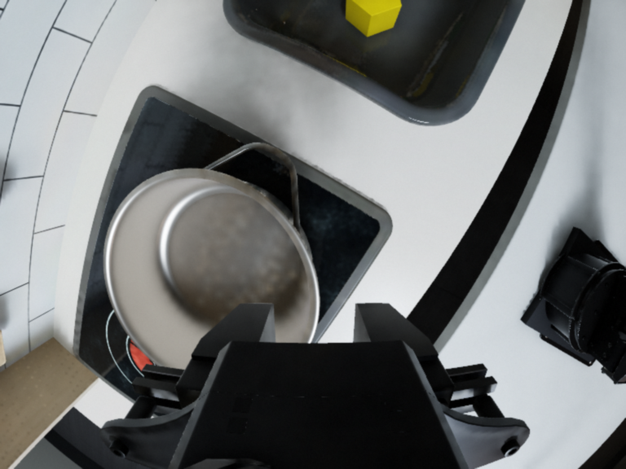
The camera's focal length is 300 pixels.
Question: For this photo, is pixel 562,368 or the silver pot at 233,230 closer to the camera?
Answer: the silver pot at 233,230

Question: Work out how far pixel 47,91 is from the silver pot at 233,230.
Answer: 15.7 centimetres

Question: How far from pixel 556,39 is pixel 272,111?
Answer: 21.7 centimetres

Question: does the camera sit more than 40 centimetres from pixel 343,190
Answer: no

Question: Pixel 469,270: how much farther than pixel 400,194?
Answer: 57.1 centimetres

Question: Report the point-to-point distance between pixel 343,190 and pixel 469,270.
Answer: 71.3 centimetres

